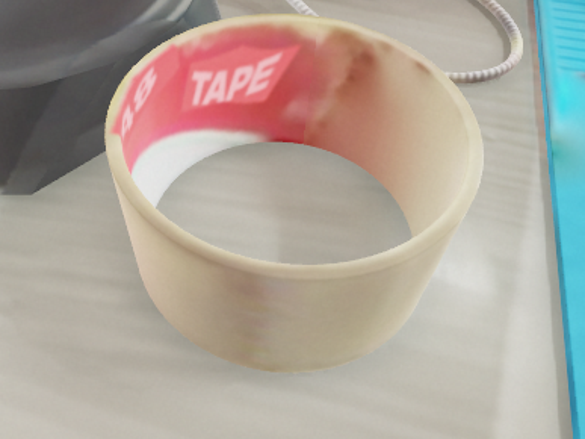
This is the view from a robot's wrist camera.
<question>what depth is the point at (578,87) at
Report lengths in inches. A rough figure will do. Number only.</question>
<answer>8</answer>
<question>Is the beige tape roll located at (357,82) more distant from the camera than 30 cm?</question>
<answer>nope</answer>
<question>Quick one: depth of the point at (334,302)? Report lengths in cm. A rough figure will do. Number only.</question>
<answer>11</answer>
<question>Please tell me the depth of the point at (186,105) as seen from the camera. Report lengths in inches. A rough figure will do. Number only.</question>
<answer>6</answer>
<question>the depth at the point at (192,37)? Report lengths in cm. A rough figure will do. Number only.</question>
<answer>14</answer>
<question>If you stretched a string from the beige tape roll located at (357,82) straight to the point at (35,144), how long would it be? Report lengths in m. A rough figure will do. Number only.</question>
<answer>0.10</answer>
